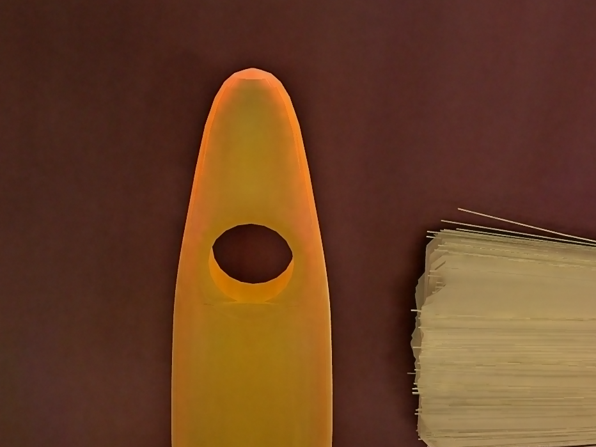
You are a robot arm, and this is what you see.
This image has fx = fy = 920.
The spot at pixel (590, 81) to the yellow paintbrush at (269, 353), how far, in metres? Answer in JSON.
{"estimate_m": 0.050}
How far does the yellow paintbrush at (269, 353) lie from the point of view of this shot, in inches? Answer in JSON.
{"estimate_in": 3.4}
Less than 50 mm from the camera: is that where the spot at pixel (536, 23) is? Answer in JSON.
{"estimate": false}
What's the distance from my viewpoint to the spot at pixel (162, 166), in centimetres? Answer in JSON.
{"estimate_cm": 10.8}
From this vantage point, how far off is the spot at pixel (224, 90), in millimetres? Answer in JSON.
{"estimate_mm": 78}
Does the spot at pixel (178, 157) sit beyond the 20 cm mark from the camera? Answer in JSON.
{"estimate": false}
